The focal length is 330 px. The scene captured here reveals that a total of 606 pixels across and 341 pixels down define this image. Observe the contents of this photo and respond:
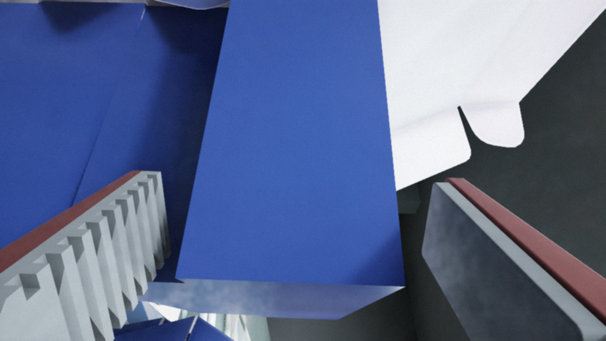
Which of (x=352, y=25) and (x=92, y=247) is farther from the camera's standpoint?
(x=352, y=25)

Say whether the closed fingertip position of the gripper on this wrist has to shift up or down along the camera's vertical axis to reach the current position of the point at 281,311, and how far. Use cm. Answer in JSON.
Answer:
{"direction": "down", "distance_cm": 4.6}

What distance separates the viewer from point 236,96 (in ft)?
0.26

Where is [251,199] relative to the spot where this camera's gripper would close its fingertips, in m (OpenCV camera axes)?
(-0.009, -0.004, -0.007)

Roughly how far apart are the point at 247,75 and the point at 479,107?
0.22m

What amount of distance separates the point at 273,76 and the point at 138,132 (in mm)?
50

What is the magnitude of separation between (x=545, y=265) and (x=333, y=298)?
51 mm

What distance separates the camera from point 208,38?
12.1 centimetres

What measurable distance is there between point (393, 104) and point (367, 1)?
0.370 feet

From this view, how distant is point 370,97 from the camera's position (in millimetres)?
79

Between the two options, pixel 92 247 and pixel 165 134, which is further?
pixel 165 134

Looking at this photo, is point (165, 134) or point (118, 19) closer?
point (165, 134)

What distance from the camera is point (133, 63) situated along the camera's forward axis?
0.379 feet

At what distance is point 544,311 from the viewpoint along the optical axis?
0.123 feet

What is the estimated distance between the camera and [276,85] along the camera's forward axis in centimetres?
8.0

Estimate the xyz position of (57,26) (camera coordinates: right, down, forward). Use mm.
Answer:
(-91, -53, 123)

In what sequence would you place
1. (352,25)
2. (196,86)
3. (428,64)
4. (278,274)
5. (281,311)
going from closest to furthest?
(278,274) → (352,25) → (196,86) → (281,311) → (428,64)

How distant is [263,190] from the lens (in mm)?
68

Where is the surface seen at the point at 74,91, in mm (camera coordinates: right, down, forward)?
(-76, -26, 111)

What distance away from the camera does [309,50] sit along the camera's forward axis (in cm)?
8.5

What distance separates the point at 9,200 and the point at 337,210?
0.314 feet

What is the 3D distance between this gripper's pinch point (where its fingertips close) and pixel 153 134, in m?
0.06

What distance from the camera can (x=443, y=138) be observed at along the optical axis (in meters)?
0.23

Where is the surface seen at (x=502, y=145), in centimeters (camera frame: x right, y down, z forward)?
(14.2, -1.8, 23.7)

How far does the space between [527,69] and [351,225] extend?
214 millimetres

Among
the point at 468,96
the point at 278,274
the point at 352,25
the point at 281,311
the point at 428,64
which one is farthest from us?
the point at 468,96

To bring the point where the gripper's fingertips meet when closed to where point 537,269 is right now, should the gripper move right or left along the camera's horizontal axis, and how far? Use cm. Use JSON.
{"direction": "right", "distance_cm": 3.1}
